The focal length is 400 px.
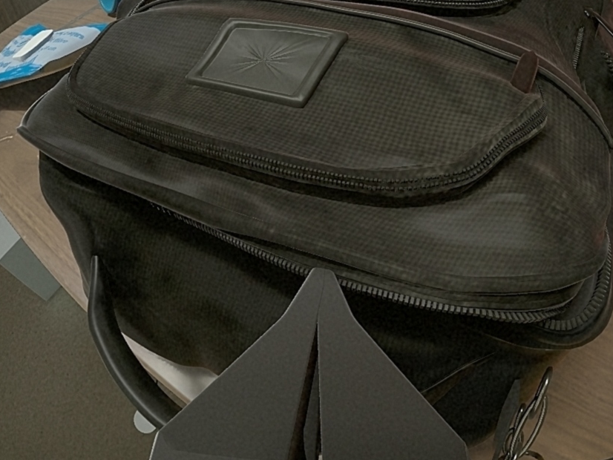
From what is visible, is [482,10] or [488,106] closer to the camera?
[488,106]

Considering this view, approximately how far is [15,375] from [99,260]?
1358 mm

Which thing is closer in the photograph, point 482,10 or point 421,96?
point 421,96

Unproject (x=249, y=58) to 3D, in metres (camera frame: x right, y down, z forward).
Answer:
(-0.023, -0.066, 0.142)

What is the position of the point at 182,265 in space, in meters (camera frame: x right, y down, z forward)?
(-0.050, 0.014, 0.154)

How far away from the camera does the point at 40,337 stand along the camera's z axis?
1.113 meters

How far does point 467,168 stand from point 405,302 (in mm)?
39

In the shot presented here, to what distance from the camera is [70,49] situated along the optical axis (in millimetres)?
345

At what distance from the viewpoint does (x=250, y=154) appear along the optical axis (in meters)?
0.119

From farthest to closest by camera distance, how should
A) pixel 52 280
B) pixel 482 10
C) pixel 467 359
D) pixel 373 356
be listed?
pixel 52 280, pixel 482 10, pixel 467 359, pixel 373 356

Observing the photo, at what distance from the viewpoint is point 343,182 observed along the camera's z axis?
0.109 m

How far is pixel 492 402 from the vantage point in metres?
0.123

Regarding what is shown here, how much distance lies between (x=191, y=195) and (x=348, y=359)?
0.085m

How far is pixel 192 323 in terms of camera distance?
0.164 metres

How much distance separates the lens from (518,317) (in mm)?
89

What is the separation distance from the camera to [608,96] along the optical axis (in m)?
0.164

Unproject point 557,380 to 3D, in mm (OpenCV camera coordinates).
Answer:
(147, 90, 189)

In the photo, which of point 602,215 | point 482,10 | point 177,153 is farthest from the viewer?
point 482,10

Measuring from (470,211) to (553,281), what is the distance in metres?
0.029

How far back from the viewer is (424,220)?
0.104m

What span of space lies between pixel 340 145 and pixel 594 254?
79mm

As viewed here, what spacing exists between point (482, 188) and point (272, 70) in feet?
0.281
